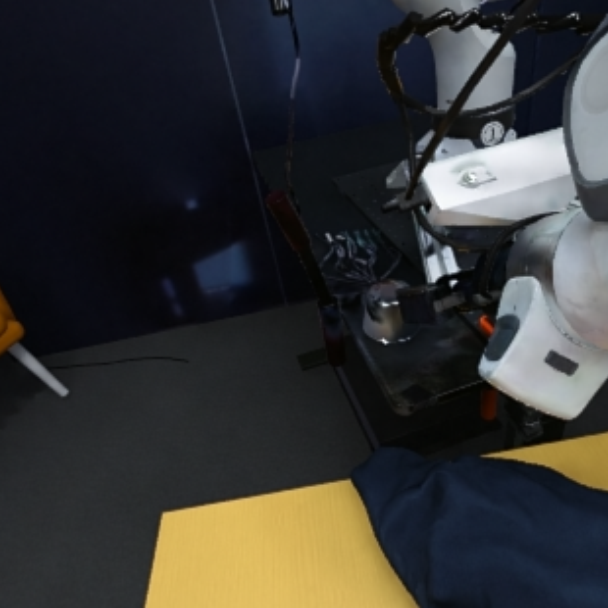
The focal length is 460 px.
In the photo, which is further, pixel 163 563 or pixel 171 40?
pixel 171 40

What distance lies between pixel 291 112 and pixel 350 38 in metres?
1.22

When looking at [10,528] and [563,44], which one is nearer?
[10,528]

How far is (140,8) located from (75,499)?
146.8cm

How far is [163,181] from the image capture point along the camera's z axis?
1.62 metres

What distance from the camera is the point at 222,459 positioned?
1.44 metres

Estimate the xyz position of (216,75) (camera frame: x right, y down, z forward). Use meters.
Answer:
(-0.281, -0.745, 1.441)

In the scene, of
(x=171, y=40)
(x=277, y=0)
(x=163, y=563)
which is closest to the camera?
(x=277, y=0)

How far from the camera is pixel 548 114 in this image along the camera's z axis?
5.386 ft

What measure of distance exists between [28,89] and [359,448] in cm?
150.3

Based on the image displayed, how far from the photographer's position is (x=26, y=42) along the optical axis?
1.33m

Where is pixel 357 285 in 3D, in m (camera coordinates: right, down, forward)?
(0.086, -0.032, 0.712)

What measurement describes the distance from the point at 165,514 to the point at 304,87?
1.38 m

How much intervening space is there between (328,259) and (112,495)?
107.6 centimetres

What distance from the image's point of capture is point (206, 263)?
6.038 ft

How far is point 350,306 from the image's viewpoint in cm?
67.3

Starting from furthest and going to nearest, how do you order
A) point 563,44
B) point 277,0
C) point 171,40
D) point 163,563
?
point 563,44
point 171,40
point 163,563
point 277,0

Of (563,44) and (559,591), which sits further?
(563,44)

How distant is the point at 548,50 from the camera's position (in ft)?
4.95

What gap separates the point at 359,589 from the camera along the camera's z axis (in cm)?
41.3

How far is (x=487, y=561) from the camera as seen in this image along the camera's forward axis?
33.9 cm

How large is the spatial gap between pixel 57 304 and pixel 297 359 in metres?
1.00

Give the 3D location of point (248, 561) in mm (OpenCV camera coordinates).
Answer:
(-52, 242, 448)
